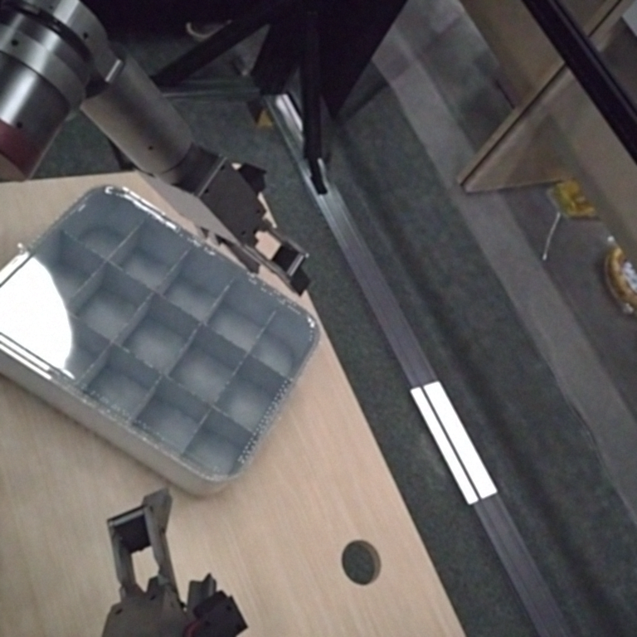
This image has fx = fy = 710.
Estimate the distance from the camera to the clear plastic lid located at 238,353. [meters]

~0.76 m.

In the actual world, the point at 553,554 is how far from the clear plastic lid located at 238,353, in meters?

~1.17 m.

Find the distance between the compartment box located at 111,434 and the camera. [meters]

~0.71 m.

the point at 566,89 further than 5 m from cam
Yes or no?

No.

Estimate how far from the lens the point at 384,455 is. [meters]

~1.57 m.

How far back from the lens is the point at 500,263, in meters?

~2.04 m.

